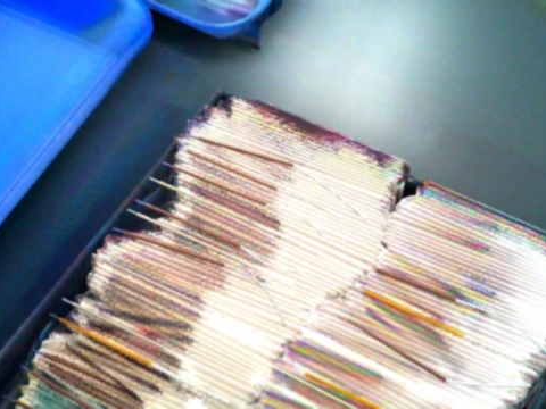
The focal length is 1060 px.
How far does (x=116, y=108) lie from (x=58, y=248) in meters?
0.09

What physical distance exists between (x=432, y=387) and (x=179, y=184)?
0.15 m

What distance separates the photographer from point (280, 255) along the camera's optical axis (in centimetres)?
47.3

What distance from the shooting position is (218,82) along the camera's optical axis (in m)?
0.57

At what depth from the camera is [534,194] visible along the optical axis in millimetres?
533

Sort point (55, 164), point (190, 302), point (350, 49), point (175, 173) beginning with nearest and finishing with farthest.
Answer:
1. point (190, 302)
2. point (175, 173)
3. point (55, 164)
4. point (350, 49)

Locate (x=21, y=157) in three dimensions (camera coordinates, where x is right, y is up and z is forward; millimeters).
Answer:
(-129, 24, 543)

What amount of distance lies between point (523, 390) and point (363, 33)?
0.777ft

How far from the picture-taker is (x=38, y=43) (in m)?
0.59

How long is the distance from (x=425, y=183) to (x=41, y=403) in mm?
201

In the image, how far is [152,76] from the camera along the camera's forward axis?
1.889ft

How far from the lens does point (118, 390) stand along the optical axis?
45.6cm

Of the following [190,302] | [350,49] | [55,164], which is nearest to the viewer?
[190,302]

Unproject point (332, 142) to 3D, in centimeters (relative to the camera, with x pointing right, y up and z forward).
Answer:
(2.9, 3.0, 51.6)

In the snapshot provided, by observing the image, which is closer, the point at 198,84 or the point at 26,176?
the point at 26,176

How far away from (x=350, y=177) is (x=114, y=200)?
0.396ft

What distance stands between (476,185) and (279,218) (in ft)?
0.38

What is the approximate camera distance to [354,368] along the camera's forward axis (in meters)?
0.45

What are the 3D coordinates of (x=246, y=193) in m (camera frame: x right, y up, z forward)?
(-0.012, 0.005, 0.488)

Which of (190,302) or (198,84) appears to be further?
(198,84)

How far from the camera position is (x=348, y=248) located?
47.2 centimetres

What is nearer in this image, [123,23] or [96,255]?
[96,255]

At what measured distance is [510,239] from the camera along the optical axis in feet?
1.58
